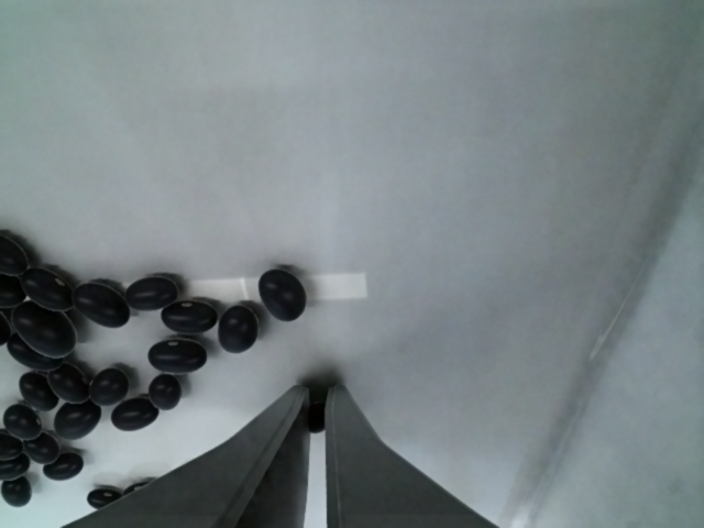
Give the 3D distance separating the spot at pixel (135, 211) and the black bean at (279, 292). The actual distance between the spot at pixel (135, 211) and the black bean at (279, 292) is close to 22 mm.
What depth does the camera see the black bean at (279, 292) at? The black bean at (279, 292) sits 93 mm from the camera.
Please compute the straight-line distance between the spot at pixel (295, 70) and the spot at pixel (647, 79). The 3D distance between the spot at pixel (295, 70) and the spot at pixel (647, 79) comes to 40 mm.
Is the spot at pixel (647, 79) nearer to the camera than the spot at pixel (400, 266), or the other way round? Checking the spot at pixel (400, 266) against the spot at pixel (647, 79), the one with less depth is the spot at pixel (647, 79).
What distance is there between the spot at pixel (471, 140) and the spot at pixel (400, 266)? Taking depth into account, the spot at pixel (471, 140) and the spot at pixel (400, 266) are 22 mm apart.
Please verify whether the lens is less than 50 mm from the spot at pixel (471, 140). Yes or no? no
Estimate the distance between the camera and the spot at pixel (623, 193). Seen from the camera, the spot at pixel (623, 193) lies at a depth of 86 mm.
